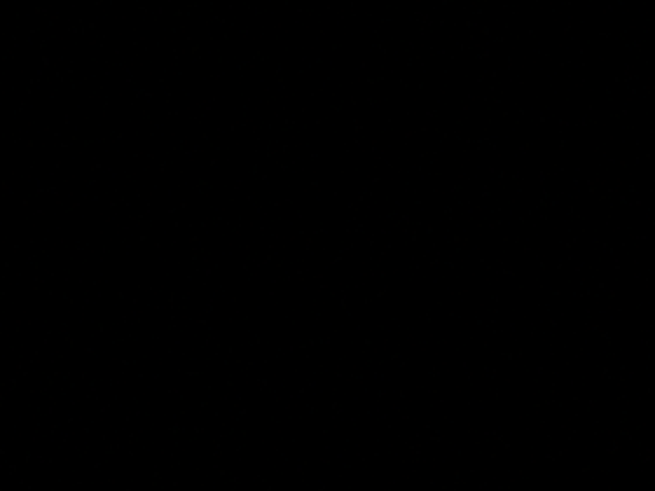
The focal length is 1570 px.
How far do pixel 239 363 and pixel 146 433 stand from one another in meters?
0.169

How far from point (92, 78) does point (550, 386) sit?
34.52 inches

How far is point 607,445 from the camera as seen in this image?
2513 millimetres

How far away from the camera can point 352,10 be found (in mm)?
2125

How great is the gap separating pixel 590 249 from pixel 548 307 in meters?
0.110

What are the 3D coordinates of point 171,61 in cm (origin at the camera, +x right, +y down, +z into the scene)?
(-20.7, -24.5, 208.7)

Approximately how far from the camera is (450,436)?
242.7 centimetres

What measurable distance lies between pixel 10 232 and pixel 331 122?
0.461 meters

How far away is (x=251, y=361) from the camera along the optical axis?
2287 mm

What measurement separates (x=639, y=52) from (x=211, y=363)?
0.769m

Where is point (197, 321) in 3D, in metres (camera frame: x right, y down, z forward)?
(-0.185, 0.108, 2.240)

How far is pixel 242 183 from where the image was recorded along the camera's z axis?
7.147ft

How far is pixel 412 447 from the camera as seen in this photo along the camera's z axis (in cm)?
241.6

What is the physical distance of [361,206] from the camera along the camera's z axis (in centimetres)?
224.0

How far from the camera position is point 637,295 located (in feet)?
7.942

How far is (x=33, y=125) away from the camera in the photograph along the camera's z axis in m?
2.071

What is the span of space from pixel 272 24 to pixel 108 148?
0.276 m

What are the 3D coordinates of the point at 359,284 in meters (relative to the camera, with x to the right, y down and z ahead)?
(0.046, 0.056, 2.285)
